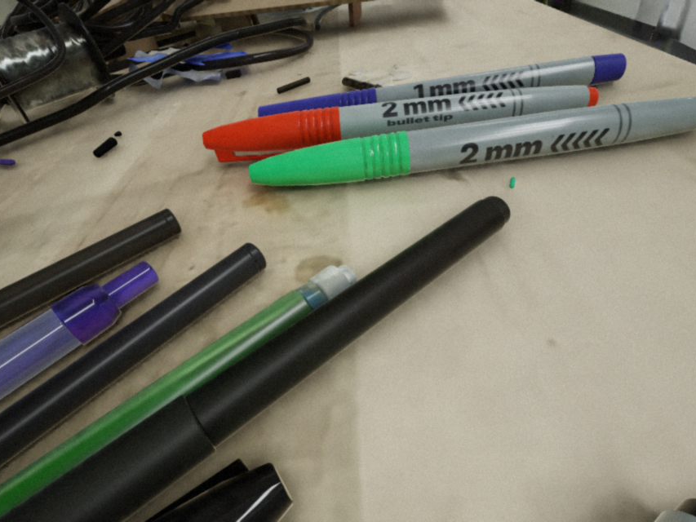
Q: Estimate depth: the long black marker located at (x=312, y=333). Round it. Reply in plain English.
A: Depth: 3 inches.
Q: Which is farther away in this picture, point (x=359, y=422) or point (x=473, y=10)? Reply in plain English.
A: Point (x=473, y=10) is the farther one.
Q: Does point (x=693, y=328) lie beyond 1 inch of the camera? (yes/no)
A: yes
Q: Can you tell how far point (x=405, y=256) is from the camera? Round it. Reply in plain English.
A: 3 inches from the camera.
Q: Please compare point (x=117, y=131) and point (x=517, y=9) and say which is nearer to the camera. Reply in plain English.
A: I'd say point (x=117, y=131).
Q: What distance is there between the long black marker located at (x=312, y=333) and point (x=405, y=256)? Round it. Reply in plain English.
A: Around 1 inch, point to point.
Q: How far is point (x=473, y=10) from point (x=117, y=131)? Round it. Reply in plain English.
A: Somewhere around 10 inches.
Q: Does point (x=165, y=75) fall at a range of less than 13 inches from the camera? (yes/no)
A: yes
